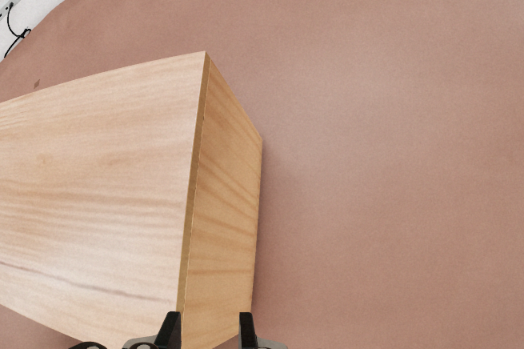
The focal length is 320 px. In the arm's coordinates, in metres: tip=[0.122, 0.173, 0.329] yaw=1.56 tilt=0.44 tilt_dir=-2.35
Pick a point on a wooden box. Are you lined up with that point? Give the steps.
Wooden box: pixel (108, 182)
Where the gripper would land: (287, 294)
Offset right in the image ≈ -0.116 m
Offset up in the image ≈ 0.100 m
Image right, in the arm's axes = (cos(yaw), sin(yaw)) = (cos(1.56), sin(1.56)) = (0.011, 1.000)
Image up, in the arm's axes = (-sin(yaw), cos(yaw)) = (-1.000, 0.011)
Move = offset right * image right + offset up * image up = -0.116 * (0.011, 1.000) + 0.100 * (-1.000, 0.011) = (-0.101, -0.115) m
Goal = tip + move = (0.122, 0.173) + (-0.101, -0.115) = (0.021, 0.058) m
Distance to move = sqrt((-0.101)^2 + (-0.115)^2) = 0.153 m
Lined up (within 0.02 m)? 0.153 >= 0.02, so no
